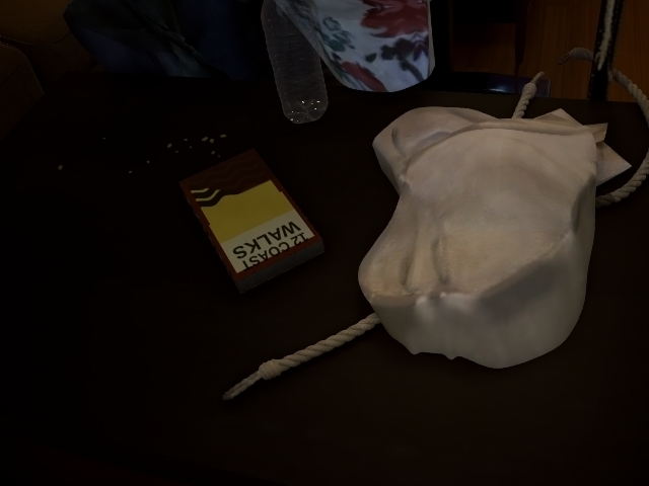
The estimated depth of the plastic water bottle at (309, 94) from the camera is 864mm.
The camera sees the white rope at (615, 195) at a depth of 724mm.
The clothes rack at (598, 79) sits 830mm from the camera.
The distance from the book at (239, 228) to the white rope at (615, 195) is 400mm.
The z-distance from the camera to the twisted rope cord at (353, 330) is 655mm.
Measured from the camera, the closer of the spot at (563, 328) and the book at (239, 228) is the spot at (563, 328).
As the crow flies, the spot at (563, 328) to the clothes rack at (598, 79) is 361mm.
